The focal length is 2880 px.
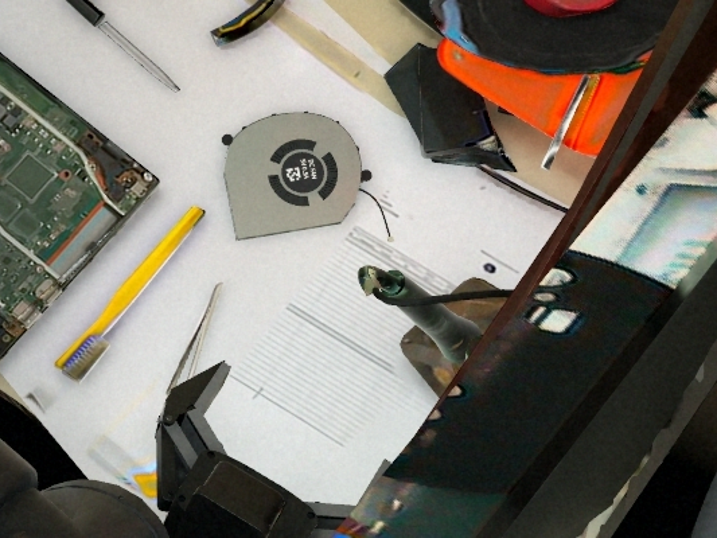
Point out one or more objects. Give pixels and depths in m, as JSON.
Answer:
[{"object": "cooling fan", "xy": [281, 151], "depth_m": 1.885}, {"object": "black screwdriver", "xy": [92, 14], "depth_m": 1.890}, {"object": "yellow brush", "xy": [97, 346], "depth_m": 1.832}, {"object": "steel tweezers", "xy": [184, 357], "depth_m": 1.840}]

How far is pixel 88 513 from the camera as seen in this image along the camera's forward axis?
50.38 inches

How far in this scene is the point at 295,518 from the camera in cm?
167.4

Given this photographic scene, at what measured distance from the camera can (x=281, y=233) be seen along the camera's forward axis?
187.4 centimetres

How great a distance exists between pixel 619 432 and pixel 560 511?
0.06m

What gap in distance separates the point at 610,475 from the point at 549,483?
9.7 centimetres

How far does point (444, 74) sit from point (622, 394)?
0.26 metres

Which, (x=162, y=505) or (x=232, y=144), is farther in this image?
(x=232, y=144)

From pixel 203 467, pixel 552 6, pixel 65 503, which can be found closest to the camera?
pixel 65 503

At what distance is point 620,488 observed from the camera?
184.3 cm

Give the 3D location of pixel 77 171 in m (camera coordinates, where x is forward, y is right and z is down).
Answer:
(1.852, -0.180, -0.063)

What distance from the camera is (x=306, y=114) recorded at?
1891 millimetres

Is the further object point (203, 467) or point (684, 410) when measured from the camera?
point (684, 410)

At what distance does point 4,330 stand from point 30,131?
13.2 centimetres

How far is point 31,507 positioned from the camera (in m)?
1.25

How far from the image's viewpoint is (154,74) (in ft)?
6.20

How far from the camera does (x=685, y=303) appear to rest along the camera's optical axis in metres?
1.81

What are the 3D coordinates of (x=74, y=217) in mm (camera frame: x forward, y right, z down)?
(1844, -181, -33)
